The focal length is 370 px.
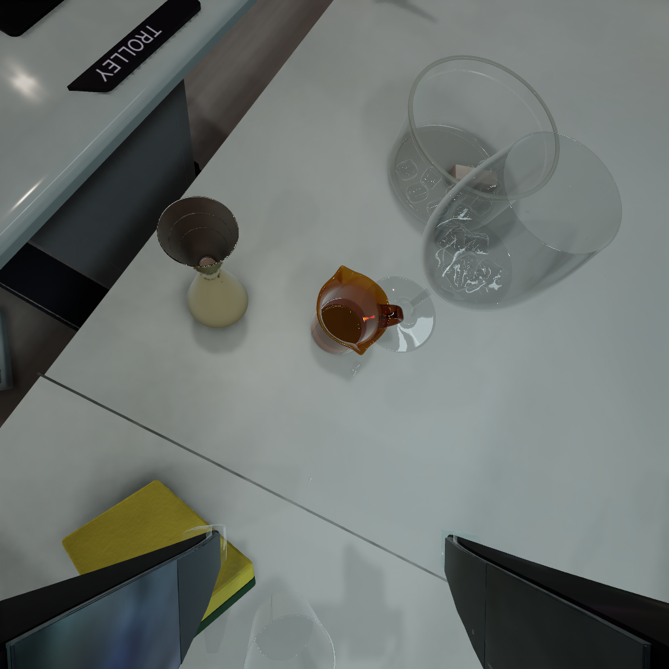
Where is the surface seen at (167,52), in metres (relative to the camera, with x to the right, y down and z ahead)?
(-0.170, -0.288, 0.380)

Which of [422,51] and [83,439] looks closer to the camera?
[83,439]

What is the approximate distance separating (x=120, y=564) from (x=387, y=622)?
29.2 centimetres

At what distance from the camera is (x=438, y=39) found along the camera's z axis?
1.505 ft

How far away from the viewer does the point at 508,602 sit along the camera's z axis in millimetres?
83

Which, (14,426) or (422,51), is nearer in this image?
(14,426)

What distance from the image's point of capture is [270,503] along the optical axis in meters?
0.301

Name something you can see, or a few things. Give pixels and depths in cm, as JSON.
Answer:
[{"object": "double-cone jigger", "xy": [192, 231], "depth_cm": 23.5}, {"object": "clear wine glass", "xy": [489, 230], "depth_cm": 17.3}, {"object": "small amber measuring cup", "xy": [338, 319], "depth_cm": 32.9}]

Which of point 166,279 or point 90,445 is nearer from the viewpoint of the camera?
point 90,445

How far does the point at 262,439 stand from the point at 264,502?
0.049 metres

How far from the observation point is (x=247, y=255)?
1.130 feet

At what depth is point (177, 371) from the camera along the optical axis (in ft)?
1.014

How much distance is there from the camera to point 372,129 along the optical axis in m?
0.407

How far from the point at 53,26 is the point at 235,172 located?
0.220 metres

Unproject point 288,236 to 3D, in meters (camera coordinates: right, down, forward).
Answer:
(-0.044, -0.094, 0.357)

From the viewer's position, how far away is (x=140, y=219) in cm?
72.5

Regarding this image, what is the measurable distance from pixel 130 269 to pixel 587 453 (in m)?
0.464

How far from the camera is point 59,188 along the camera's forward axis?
13.21 inches
